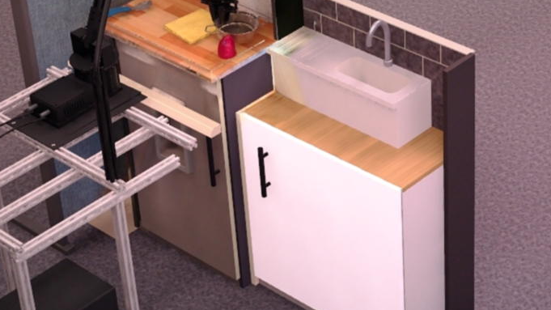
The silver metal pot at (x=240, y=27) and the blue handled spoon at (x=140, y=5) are 0.27 m apart.
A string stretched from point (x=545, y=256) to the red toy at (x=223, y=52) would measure 0.95 m.
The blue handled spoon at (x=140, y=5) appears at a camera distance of 3.82 m.
